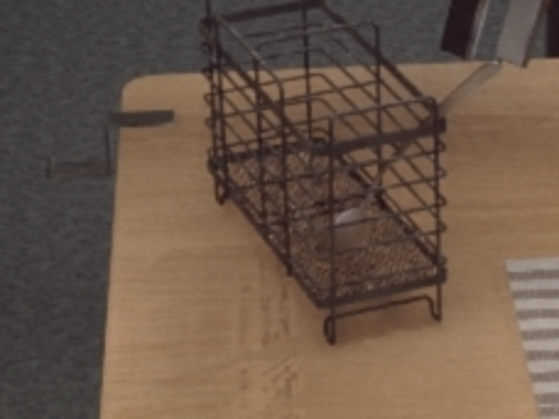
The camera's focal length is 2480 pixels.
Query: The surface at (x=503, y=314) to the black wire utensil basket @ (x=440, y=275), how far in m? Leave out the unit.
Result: 0.05
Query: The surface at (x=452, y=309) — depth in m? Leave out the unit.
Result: 1.42
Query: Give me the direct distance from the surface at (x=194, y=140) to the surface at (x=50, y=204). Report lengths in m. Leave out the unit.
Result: 1.30
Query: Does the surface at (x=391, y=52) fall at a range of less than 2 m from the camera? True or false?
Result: False
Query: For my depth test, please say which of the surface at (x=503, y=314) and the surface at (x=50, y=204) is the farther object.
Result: surface at (x=50, y=204)
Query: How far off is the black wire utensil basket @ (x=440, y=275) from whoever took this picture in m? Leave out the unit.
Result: 1.39
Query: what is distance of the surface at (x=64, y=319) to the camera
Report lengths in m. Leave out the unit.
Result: 2.67
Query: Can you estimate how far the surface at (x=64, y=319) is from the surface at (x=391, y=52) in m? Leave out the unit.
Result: 0.77
